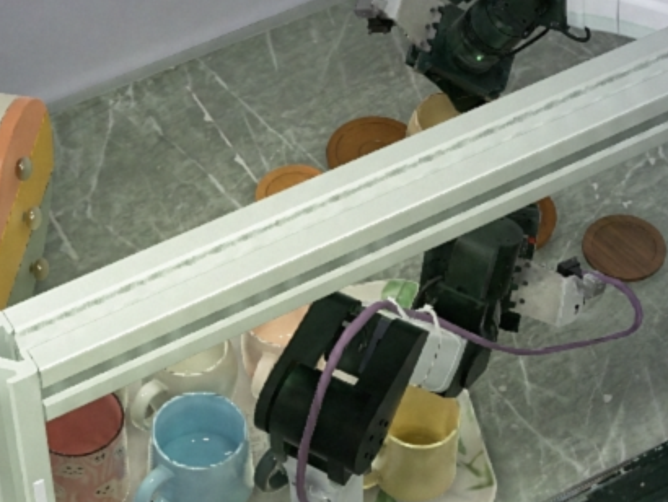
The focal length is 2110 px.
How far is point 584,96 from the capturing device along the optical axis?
1.051 metres

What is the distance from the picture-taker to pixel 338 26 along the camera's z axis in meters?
2.487

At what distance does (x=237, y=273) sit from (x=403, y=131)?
1.417 meters

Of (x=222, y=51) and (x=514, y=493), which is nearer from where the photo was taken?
(x=514, y=493)

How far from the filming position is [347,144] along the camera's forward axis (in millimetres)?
2351

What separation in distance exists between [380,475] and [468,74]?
0.403m

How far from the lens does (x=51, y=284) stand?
2226 mm

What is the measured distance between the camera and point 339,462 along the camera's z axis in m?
1.616

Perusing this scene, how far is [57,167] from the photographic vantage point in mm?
2333

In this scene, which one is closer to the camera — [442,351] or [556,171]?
[556,171]

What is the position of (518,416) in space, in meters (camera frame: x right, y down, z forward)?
(0.187, 0.167, 2.133)

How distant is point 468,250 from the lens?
6.071ft

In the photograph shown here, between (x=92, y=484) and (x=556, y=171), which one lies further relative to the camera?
(x=92, y=484)

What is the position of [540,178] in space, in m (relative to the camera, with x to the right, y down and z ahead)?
(0.101, -0.036, 1.036)

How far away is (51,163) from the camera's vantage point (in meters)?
2.201

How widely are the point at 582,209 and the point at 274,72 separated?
1.300 ft

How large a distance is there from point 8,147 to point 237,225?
3.513 feet
